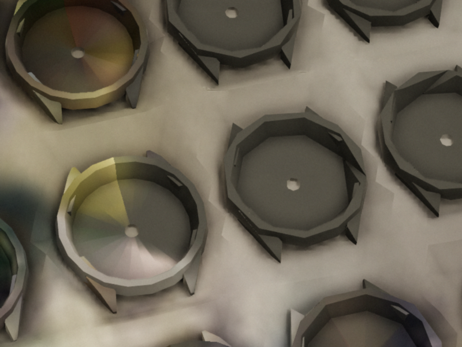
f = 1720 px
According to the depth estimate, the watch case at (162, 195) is 53.3 cm from the camera.
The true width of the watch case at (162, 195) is 4.6 cm.
